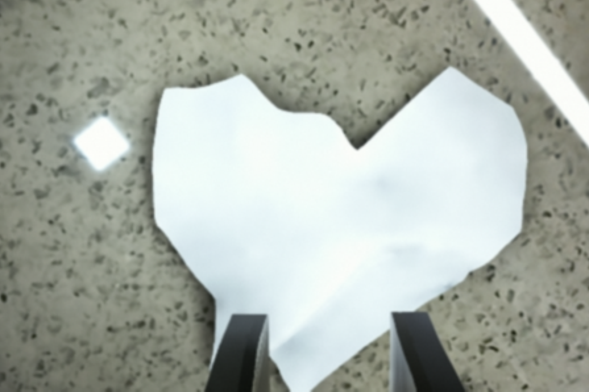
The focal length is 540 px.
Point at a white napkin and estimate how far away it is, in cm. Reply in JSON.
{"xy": [324, 207], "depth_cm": 18.5}
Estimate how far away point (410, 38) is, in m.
0.19
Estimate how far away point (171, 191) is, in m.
0.19
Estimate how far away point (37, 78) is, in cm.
19.3
